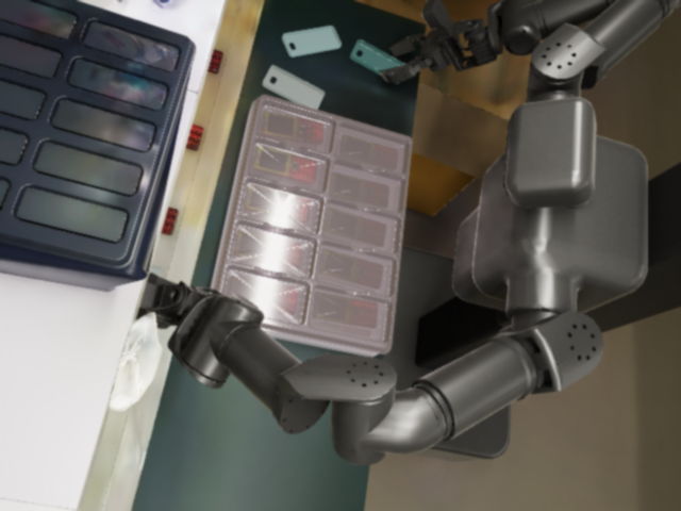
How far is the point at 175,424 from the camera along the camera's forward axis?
3.722 ft

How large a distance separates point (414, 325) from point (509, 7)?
894 millimetres

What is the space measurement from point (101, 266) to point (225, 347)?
23.0 cm

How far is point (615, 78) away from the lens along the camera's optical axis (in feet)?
9.53

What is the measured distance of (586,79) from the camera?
1.09 m

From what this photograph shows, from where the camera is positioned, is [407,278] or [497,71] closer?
[407,278]

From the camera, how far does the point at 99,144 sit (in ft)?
2.43

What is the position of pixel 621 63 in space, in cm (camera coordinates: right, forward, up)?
(131.7, 295.1, 89.9)

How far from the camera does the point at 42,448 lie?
2.286 feet

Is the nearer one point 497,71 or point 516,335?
point 516,335

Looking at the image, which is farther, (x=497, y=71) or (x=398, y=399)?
(x=497, y=71)

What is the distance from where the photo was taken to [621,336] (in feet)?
7.97

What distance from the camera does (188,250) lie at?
124.6 centimetres

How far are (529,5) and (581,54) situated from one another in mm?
330

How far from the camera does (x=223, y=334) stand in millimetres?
883

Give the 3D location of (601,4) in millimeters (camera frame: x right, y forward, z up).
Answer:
(503, 1215, 483)

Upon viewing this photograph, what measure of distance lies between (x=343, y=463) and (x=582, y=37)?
0.86 metres

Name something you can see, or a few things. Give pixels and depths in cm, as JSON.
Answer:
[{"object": "white crumpled bag", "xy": [137, 369], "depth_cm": 75.5}, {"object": "plastic tray", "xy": [308, 177], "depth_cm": 130.9}, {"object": "teal phone case", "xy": [372, 53], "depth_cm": 154.9}]
